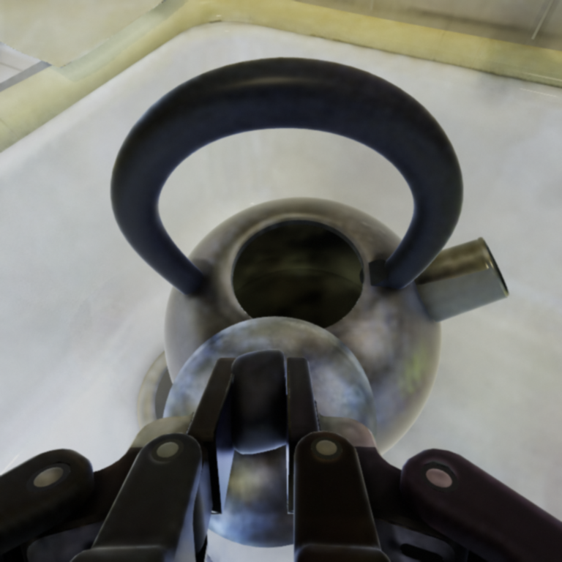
The distance from the camera to the surface at x=233, y=301 is 173 millimetres.
The distance from the camera to the steel kettle seen at x=387, y=273 is 170 millimetres.
The distance from the camera to the surface at x=258, y=370 is 95 millimetres.
The distance from the camera to the surface at x=159, y=294 is 331 millimetres.
The distance from the camera to the surface at x=225, y=123 is 99 millimetres.
The distance from the camera to the surface at x=77, y=396 is 283 millimetres.
The surface at x=113, y=471 and the surface at x=0, y=9 differ in depth, and the closer of them is the surface at x=113, y=471.
